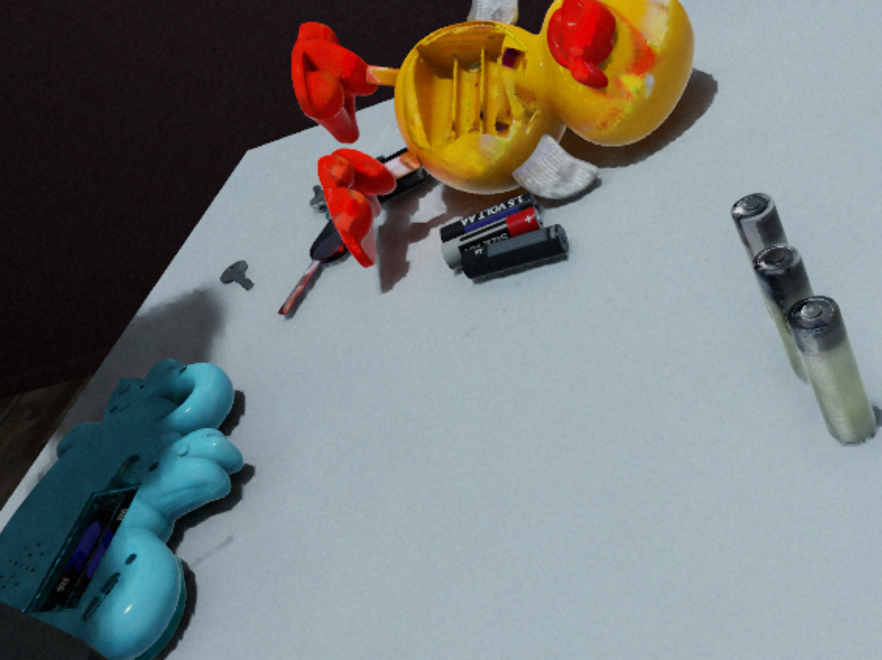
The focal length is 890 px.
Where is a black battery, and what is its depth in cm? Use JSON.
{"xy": [497, 251], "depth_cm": 40.7}
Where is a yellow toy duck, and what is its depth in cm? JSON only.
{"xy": [628, 69], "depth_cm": 40.3}
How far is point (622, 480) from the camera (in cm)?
29.5
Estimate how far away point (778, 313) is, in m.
0.271
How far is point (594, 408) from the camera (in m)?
0.325
